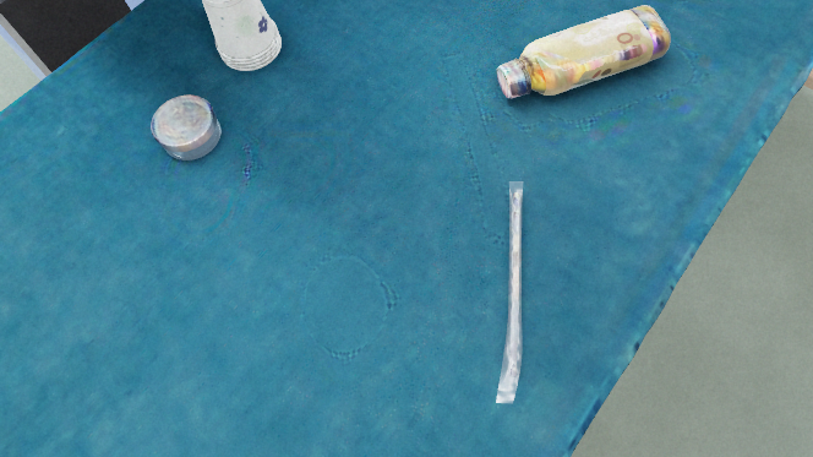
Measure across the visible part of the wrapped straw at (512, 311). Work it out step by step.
True span ≈ 21.9 cm
Endpoints: (507, 402), (521, 181)
Apparent span = √((521 - 507)² + (402 - 181)²) = 221 px
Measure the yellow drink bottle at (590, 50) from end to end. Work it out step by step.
True span ≈ 15.9 cm
Endpoints: (529, 72), (665, 25)
Apparent span = √((665 - 529)² + (72 - 25)²) = 144 px
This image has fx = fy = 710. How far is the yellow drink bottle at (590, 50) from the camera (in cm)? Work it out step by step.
Depth = focal length × true span / apparent span = 710 × 15.9 / 144 = 78.4 cm
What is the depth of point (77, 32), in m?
1.005
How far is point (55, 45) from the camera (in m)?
0.990
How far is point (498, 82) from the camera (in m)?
0.788
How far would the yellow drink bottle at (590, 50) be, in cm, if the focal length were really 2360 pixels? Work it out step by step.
Depth = focal length × true span / apparent span = 2360 × 15.9 / 144 = 260.6 cm
